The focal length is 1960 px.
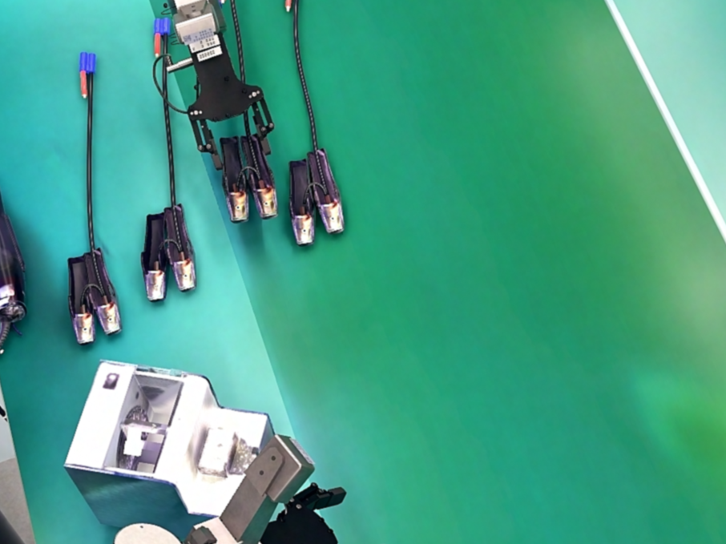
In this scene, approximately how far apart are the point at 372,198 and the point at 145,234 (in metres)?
0.269

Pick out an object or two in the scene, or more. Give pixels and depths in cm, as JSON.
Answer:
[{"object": "dark purple cable clamp", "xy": [332, 206], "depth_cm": 226.5}]

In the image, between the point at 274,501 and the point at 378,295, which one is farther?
the point at 378,295

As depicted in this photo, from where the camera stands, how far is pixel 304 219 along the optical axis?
2262mm

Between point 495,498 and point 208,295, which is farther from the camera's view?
point 208,295

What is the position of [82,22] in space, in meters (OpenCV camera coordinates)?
(-0.354, -0.315, 2.474)

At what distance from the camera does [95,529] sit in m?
2.100

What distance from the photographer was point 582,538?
2014mm

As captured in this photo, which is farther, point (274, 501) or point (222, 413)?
point (222, 413)

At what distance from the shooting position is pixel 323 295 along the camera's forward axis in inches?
87.18

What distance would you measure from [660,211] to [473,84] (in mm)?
288

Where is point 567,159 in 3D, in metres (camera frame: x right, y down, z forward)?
(0.237, -0.130, 2.260)

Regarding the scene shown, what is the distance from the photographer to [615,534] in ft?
6.598

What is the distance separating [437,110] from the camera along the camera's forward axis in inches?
91.50

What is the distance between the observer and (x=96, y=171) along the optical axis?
2.349 meters

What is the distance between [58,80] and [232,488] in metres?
0.674

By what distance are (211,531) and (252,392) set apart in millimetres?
383

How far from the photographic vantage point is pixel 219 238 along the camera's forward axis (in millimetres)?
2271
